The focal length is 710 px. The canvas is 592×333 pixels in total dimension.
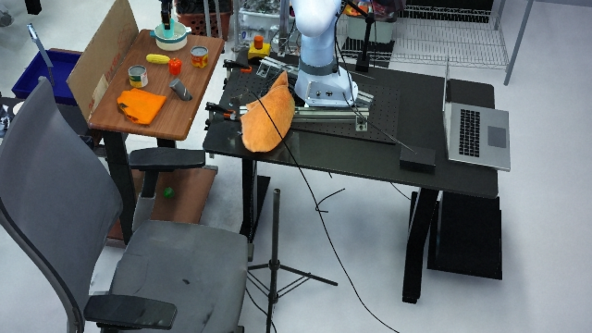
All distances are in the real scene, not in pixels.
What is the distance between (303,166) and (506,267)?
1148 mm

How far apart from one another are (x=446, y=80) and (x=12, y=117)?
1.558 metres

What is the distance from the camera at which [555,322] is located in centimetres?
278.6

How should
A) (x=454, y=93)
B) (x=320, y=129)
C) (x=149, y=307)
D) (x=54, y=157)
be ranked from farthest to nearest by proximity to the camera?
1. (x=454, y=93)
2. (x=320, y=129)
3. (x=54, y=157)
4. (x=149, y=307)

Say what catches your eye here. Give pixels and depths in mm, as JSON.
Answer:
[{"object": "laptop", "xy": [485, 125], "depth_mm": 2509}, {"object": "clamp", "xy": [228, 64], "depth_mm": 2659}, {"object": "folded orange cloth", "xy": [136, 112], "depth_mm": 2461}, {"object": "grey office chair", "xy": [42, 180], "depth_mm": 1981}]

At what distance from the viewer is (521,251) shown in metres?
3.041

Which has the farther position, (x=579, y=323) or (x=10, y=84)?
(x=10, y=84)

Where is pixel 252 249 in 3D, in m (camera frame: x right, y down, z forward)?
(-0.148, 0.284, 2.424)

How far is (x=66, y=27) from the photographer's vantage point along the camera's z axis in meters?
4.203

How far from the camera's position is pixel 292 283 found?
2769 mm

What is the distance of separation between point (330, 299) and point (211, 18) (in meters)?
1.873

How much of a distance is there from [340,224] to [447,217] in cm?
48.0

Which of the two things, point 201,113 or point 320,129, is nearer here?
point 320,129

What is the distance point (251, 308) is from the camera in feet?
9.216

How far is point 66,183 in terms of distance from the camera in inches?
81.81

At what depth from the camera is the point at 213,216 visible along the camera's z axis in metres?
3.151

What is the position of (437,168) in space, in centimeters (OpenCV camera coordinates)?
(47.4, 0.8, 236.1)

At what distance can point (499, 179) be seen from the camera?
10.983 feet
